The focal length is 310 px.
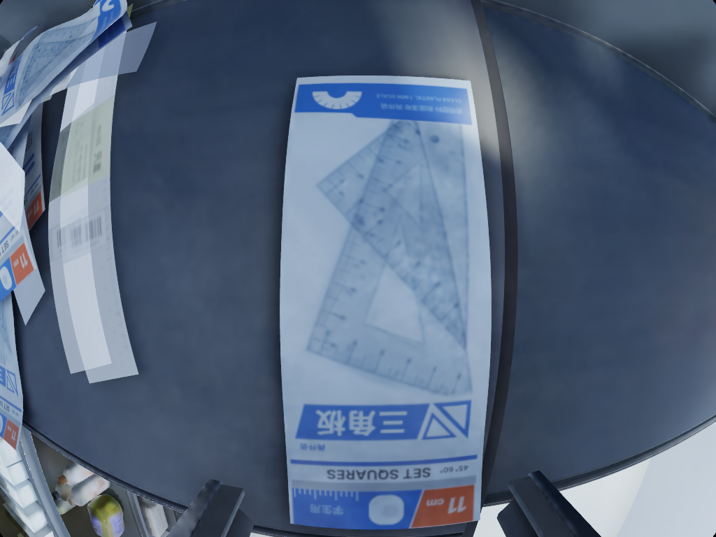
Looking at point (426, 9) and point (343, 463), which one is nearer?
point (343, 463)

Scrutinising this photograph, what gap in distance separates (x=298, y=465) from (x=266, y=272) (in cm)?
7.5

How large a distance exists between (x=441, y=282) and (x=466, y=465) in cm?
7.3

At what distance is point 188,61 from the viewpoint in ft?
0.389

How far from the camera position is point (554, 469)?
0.110 meters

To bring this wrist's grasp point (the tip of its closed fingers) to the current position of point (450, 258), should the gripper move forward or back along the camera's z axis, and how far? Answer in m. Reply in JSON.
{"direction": "forward", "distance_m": 0.017}

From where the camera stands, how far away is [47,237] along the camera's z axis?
11.1 centimetres

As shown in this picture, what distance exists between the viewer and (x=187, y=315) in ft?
0.355

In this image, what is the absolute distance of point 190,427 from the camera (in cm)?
10.4

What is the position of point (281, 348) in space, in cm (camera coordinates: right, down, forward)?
(-2.7, 2.8, 10.2)

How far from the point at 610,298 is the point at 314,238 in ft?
0.476

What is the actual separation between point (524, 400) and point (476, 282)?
2.46 inches

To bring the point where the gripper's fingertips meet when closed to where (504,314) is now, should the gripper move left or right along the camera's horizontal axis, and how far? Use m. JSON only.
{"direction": "right", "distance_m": 0.053}

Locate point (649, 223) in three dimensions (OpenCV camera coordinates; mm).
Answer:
(170, -26, 121)

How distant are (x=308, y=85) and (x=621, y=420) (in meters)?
0.234

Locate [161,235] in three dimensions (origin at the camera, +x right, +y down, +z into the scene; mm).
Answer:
(-83, -14, 111)

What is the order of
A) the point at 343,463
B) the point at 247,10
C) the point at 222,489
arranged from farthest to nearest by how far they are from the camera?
the point at 247,10 → the point at 343,463 → the point at 222,489

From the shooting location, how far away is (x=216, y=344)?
0.352ft

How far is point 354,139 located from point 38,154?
21.0cm

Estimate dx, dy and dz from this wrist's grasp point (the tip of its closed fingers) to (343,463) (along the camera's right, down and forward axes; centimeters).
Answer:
(-1.2, -0.2, 1.0)

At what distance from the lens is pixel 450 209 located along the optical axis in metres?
0.109

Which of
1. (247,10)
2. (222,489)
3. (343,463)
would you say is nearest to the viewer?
(222,489)

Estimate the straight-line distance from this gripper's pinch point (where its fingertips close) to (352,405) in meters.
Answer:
0.030

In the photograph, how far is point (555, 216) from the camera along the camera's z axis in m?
0.121

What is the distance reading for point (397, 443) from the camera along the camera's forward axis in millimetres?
101

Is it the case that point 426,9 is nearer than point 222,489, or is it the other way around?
point 222,489

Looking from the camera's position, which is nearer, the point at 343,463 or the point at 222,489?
the point at 222,489
